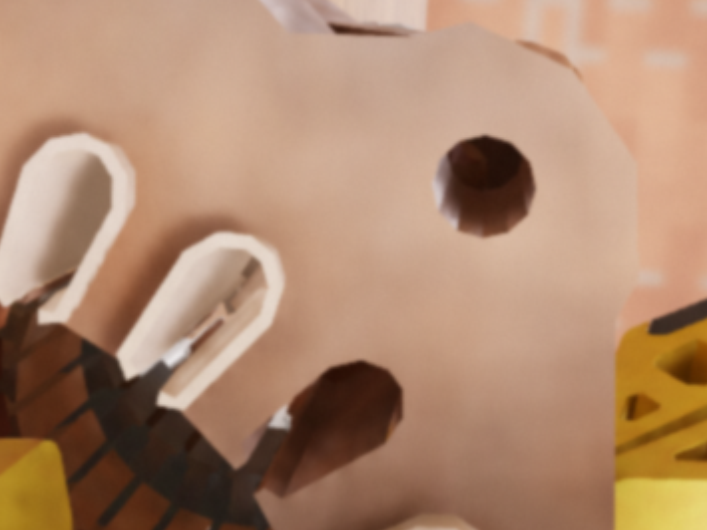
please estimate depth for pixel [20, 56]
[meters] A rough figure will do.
0.07 meters.
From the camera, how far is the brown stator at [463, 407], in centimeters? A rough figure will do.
7 centimeters.
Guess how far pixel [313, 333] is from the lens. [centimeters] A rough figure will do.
7 centimeters.
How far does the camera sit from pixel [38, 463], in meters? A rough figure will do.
0.10 meters.
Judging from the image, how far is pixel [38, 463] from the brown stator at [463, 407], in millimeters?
44 millimeters.
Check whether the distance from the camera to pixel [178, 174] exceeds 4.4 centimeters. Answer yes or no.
Yes.
